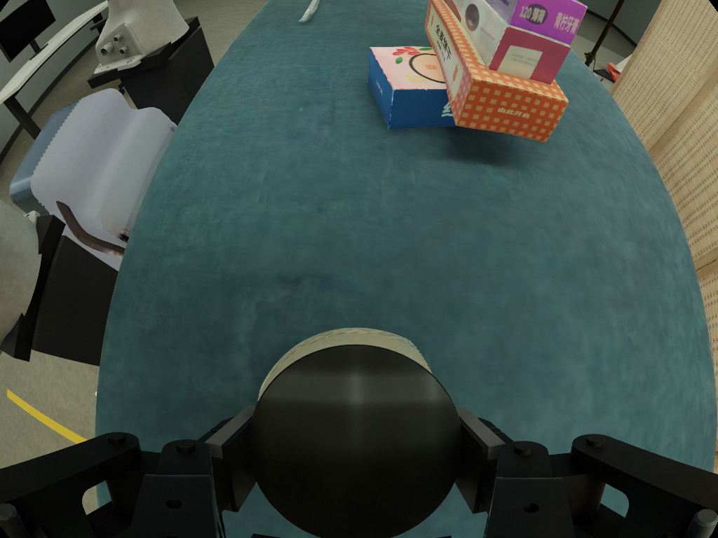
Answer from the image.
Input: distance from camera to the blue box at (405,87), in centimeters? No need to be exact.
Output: It's about 24 centimeters away.
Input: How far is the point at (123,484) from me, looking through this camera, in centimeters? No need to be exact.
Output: 4 centimeters, roughly.
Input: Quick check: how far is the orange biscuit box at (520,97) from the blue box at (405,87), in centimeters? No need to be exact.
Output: Approximately 10 centimeters.
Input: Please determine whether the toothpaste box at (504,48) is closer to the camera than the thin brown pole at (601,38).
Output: yes
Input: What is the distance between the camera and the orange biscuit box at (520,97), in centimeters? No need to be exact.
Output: Approximately 19 centimeters.
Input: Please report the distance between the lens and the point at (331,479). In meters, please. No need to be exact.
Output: Estimated at 0.07 meters.
